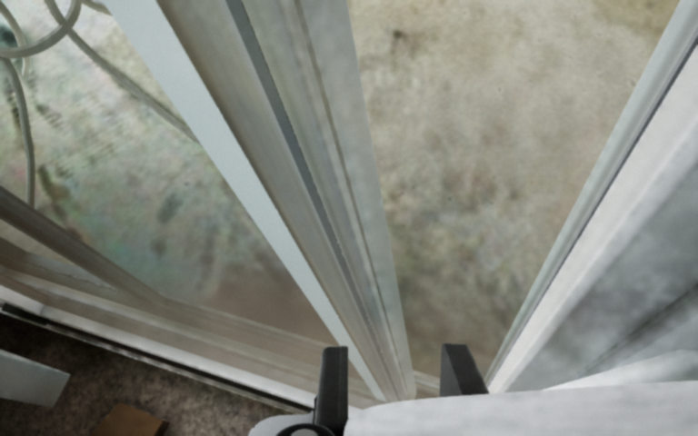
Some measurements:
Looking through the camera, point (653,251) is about 10.1 cm away.
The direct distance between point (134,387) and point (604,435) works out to 122.7 cm.
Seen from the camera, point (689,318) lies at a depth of 11.1 cm.
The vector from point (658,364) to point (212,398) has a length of 112.7 cm.
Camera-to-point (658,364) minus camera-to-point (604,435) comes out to 3.9 cm.
